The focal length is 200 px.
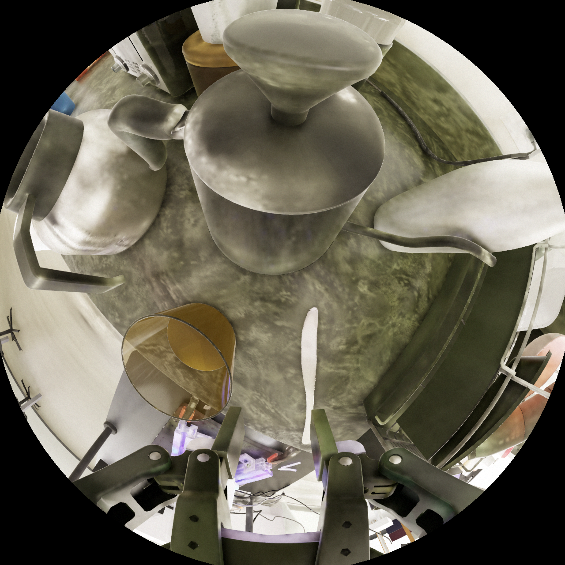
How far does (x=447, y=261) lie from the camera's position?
9.53 inches

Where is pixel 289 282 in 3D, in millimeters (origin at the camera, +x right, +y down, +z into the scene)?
(8, 0, 226)

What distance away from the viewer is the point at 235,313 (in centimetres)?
22.5

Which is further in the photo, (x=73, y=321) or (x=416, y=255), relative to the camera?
(x=73, y=321)

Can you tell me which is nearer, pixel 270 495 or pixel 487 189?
pixel 487 189

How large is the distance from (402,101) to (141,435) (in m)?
1.002

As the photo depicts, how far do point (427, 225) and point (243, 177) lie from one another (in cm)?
15.0

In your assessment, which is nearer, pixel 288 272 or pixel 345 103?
pixel 345 103

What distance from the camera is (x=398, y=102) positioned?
8.11 inches

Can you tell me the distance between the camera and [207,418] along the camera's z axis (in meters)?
0.145

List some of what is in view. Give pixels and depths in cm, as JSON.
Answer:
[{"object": "steel coffee carafe", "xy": [75, 213], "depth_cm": 9.2}, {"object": "black dish rack", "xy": [459, 368], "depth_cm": 14.8}, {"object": "gooseneck kettle", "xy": [282, 245], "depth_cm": 10.5}]

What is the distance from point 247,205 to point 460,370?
258 millimetres

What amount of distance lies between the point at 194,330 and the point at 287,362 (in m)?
0.120

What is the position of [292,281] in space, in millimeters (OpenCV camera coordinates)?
(11, -1, 226)

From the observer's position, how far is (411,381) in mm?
247

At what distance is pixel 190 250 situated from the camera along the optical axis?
213mm

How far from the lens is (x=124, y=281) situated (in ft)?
0.545

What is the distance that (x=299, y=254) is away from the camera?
130 millimetres
